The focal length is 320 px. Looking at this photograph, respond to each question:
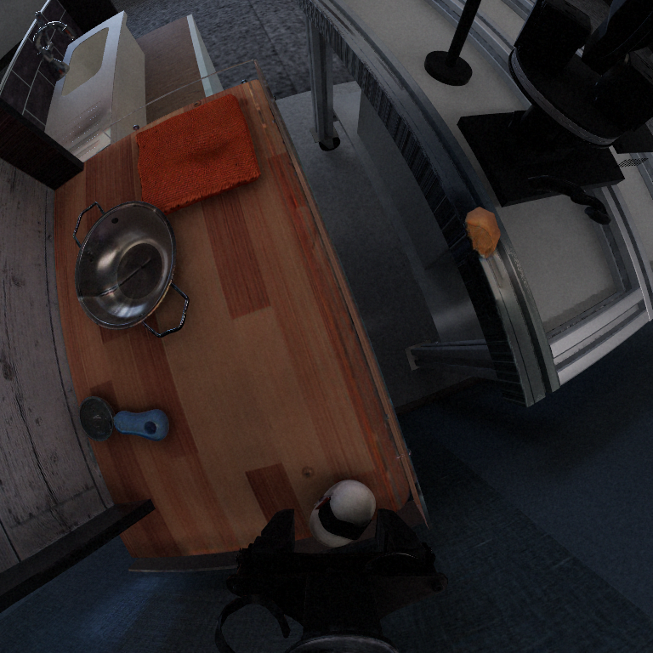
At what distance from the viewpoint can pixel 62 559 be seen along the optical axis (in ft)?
0.336

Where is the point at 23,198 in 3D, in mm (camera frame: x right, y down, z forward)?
(-289, -122, 188)

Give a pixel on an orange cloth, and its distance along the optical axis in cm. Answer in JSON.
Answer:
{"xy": [184, 147], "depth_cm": 22.3}

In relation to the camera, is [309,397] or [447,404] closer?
[309,397]

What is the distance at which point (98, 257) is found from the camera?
0.216 m

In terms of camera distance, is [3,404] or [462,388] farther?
[462,388]

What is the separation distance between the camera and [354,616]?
82mm

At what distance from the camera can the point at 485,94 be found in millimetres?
281

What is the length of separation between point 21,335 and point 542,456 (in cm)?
52.2

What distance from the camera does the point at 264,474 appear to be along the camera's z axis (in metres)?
0.214

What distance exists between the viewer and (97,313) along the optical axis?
202 mm

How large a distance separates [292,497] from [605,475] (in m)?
0.282

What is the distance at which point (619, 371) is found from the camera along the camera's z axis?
0.359 m

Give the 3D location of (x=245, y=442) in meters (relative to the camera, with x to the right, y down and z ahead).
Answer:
(-0.059, 0.084, 0.216)

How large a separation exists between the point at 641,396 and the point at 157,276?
55.4 centimetres

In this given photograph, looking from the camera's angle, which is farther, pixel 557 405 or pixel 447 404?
pixel 447 404

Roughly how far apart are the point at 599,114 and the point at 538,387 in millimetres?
211

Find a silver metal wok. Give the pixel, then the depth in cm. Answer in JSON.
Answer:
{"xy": [139, 239], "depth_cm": 22.6}

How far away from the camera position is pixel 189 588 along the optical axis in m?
0.236
